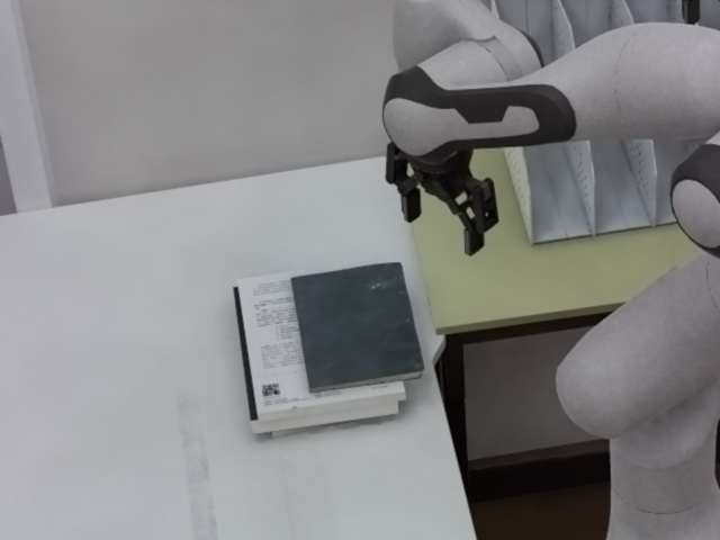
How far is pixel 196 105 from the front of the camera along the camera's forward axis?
3449mm

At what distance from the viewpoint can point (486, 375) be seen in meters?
3.84

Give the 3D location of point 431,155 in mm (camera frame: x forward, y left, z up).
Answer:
(2538, -72, 115)

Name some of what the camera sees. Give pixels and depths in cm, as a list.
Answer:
- white book (285, 365): 314.3 cm
- thin book (361, 300): 320.9 cm

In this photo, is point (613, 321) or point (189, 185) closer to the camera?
point (613, 321)

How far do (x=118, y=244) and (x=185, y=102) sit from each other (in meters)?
0.21

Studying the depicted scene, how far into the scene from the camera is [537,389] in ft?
12.72

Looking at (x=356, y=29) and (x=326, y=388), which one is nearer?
(x=326, y=388)

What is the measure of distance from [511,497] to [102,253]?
90.2 centimetres

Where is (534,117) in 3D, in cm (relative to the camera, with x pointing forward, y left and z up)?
(241.2, -16.7, 14.6)

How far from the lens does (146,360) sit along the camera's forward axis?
3250 mm

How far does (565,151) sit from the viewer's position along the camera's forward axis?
3476 mm

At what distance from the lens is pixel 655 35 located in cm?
234.1

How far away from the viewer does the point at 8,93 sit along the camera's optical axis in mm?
3388

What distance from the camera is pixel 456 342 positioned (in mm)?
3267

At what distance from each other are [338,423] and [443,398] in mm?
251

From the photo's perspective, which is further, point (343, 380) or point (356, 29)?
point (356, 29)

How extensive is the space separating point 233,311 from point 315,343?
0.19 meters
